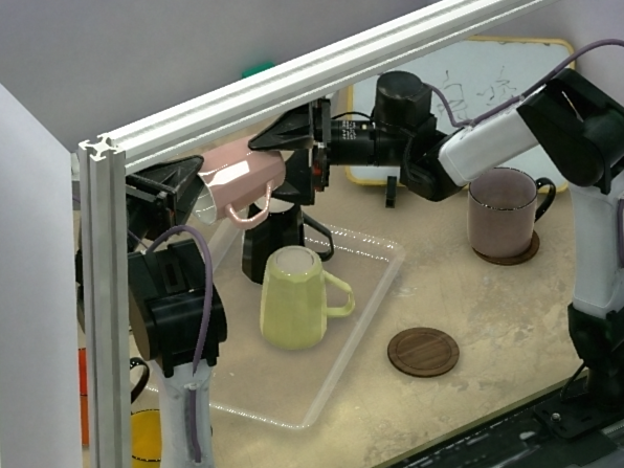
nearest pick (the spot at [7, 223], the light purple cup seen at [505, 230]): The spot at [7, 223]
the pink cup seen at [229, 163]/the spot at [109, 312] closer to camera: The spot at [109, 312]
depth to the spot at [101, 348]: 2.9 m
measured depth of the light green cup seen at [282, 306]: 3.9 m
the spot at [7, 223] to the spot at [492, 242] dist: 1.3 m
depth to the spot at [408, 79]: 3.9 m
